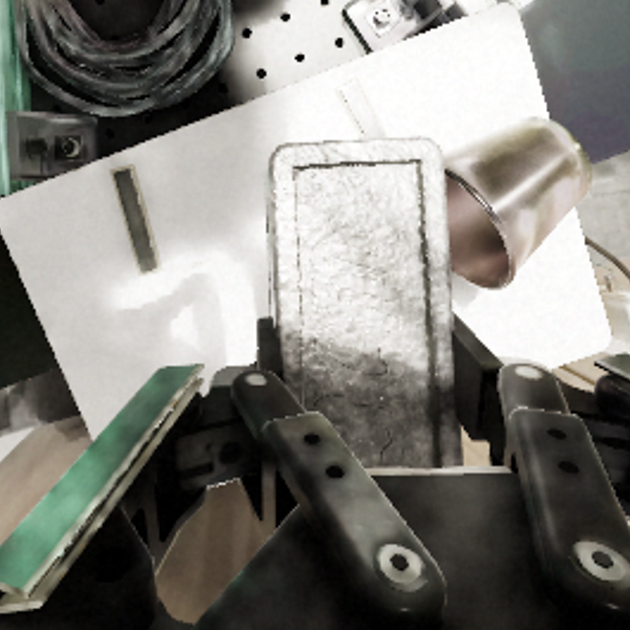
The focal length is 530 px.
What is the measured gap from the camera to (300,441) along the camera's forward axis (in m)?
0.095

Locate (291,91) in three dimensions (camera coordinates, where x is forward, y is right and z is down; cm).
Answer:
(26.5, -1.8, -12.2)

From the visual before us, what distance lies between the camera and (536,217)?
0.239 metres

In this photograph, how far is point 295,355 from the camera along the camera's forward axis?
0.492ft

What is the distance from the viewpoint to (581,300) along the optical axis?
320 millimetres

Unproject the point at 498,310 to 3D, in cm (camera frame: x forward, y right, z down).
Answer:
(31.4, 9.4, -0.9)

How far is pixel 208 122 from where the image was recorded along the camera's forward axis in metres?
0.263

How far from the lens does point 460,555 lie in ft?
0.277

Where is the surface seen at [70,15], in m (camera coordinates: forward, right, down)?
(0.268, -0.147, -0.178)

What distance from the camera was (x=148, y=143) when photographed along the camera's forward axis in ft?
0.856

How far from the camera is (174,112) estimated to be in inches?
11.88

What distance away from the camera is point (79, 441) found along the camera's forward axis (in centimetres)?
95.1

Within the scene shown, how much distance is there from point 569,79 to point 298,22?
17.5 cm
